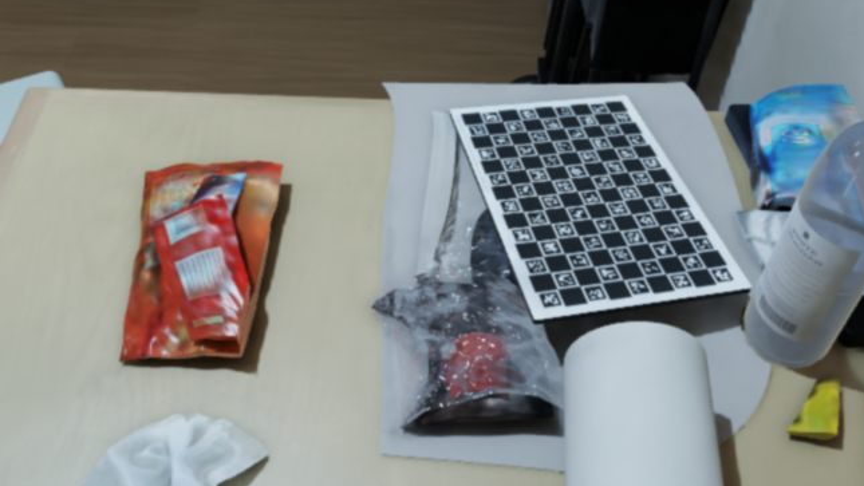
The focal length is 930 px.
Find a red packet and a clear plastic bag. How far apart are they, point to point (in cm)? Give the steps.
Red packet: pixel (204, 240), depth ~ 78.3 cm
Clear plastic bag: pixel (470, 334), depth ~ 74.6 cm
Gap in the image plane ~ 23.9 cm
Depth gap = 78.3 - 74.6 = 3.7 cm
Straight-line distance = sqrt(gap in the image plane**2 + depth gap**2) = sqrt(23.9**2 + 3.7**2) = 24.2 cm
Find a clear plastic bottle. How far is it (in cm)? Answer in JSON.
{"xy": [820, 285], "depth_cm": 72.1}
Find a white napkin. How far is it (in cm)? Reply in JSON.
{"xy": [208, 454], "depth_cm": 69.6}
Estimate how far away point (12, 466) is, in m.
0.691
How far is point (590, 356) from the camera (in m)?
0.687
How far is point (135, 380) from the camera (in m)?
0.747
